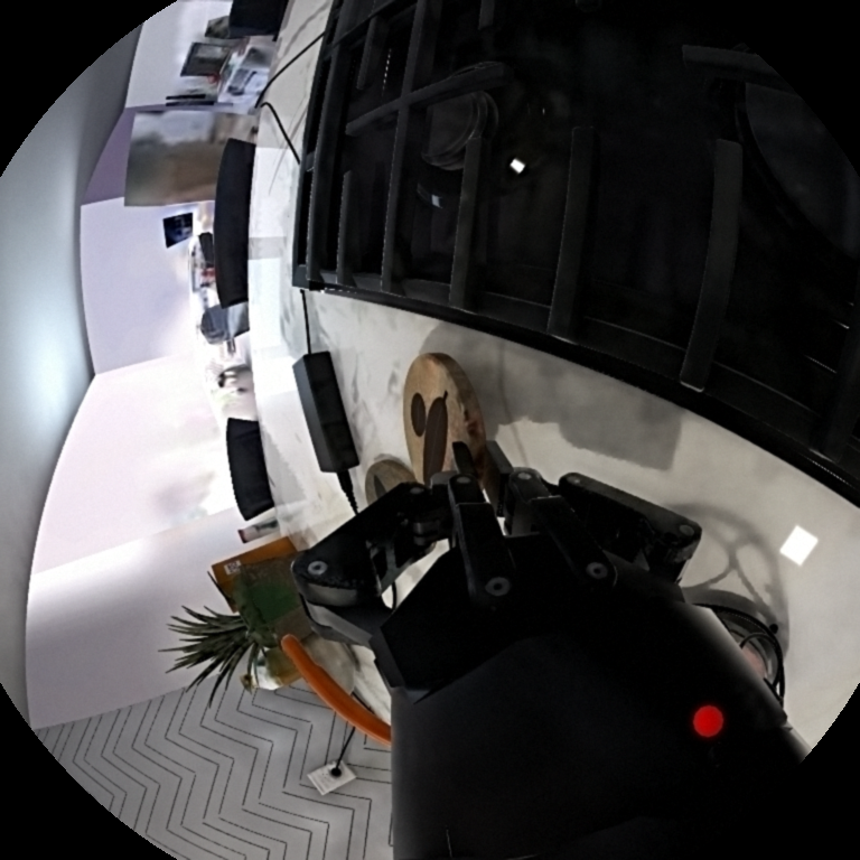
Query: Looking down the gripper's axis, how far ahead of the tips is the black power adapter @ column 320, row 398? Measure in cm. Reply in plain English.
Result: Estimated 17.5 centimetres.
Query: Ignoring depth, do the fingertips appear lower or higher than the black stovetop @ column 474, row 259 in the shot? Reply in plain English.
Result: In the shot, the fingertips appear lower than the black stovetop @ column 474, row 259.
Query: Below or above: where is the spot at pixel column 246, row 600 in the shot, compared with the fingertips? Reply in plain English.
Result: In the shot, the spot at pixel column 246, row 600 is below the fingertips.
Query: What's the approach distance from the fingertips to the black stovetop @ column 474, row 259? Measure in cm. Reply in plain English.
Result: Something like 1.5 centimetres.
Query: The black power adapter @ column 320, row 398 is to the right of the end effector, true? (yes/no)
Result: No
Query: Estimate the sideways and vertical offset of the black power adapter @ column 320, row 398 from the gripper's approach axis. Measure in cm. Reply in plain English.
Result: Go 12.0 centimetres left and 1.3 centimetres down.
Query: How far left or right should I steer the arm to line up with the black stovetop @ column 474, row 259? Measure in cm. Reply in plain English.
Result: Roughly 0.1 centimetres right.
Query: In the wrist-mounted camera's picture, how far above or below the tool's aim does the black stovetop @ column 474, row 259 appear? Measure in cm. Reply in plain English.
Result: A correction of 9.9 centimetres up.
